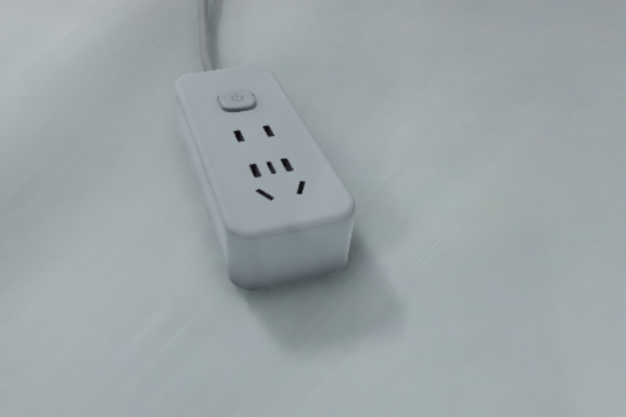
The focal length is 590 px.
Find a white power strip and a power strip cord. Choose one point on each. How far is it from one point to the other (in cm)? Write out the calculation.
White power strip: pixel (261, 227), depth ≈ 20.1 cm
Power strip cord: pixel (204, 18), depth ≈ 37.7 cm
Gap in the image plane ≈ 12.3 cm
Depth gap = 37.7 - 20.1 = 17.6 cm
Distance = sqrt(gap in the image plane^2 + depth gap^2) = sqrt(12.3^2 + 17.6^2) = 21.5 cm
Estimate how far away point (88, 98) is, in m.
0.33
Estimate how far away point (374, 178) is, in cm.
27.0
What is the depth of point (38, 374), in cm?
19.1
